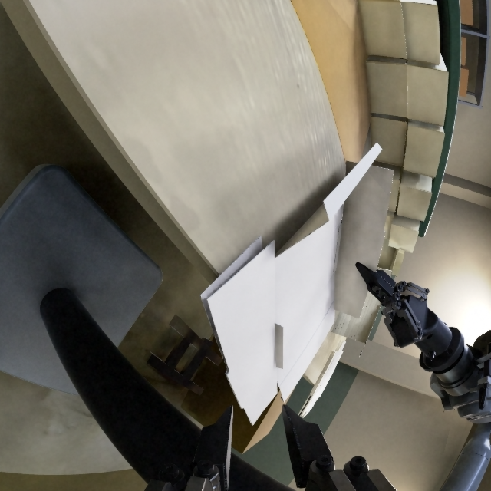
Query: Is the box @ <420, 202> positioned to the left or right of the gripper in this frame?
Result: I'm going with right.
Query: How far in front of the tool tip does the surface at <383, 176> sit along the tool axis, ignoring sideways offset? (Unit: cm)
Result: It's 7.0 centimetres.
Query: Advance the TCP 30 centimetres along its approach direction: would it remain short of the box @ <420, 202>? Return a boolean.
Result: False
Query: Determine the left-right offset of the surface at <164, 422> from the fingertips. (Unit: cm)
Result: Something like 12.2 centimetres left.
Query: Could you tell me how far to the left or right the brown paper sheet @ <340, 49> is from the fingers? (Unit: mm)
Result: Roughly 75 millimetres right.
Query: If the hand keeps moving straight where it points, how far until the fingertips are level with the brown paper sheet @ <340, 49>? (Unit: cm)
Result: Still 1.3 centimetres.
